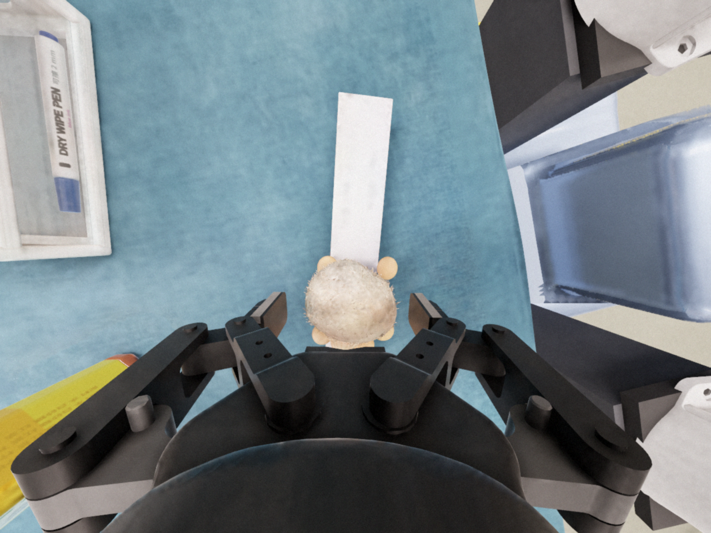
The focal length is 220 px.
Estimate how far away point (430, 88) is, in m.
0.208
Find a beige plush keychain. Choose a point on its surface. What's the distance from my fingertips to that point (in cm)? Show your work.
Where the fingertips would meet: at (348, 303), depth ~ 15.3 cm
Beige plush keychain: at (336, 298), depth ~ 14.2 cm
Ahead = object depth - fingertip depth = 14.2 - 15.3 = -1.1 cm
Right of the fingertips ~ -0.7 cm
Down from the fingertips ~ -0.5 cm
Straight-line distance = sqrt(ahead**2 + right**2 + down**2) = sqrt((-1.1)**2 + (-0.7)**2 + (-0.5)**2) = 1.4 cm
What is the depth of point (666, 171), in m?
0.212
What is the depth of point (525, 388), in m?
0.070
